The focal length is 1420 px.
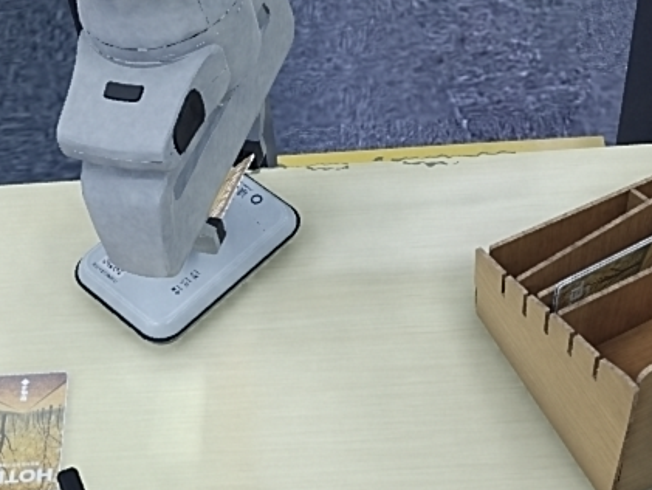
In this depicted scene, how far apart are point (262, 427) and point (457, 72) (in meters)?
1.251

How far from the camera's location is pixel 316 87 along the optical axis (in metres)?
2.027

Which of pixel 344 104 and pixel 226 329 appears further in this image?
pixel 344 104

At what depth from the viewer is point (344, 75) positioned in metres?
2.038

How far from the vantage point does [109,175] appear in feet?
2.390

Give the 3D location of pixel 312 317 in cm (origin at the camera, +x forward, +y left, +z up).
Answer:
(89.4, 0.9, -4.5)

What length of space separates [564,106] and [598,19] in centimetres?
17.8

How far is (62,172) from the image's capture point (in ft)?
6.433

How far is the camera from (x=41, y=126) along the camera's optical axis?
201.7 centimetres

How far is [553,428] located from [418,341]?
9.9 centimetres

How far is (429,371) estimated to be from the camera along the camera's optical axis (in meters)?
0.864

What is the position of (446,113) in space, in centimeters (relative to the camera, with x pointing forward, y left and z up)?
(197.9, -16.7, 18.1)

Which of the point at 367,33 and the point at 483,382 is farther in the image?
the point at 367,33

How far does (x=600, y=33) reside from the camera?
6.740 feet

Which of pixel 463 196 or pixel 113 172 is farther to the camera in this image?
pixel 463 196

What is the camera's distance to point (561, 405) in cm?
80.5

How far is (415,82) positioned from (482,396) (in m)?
1.212
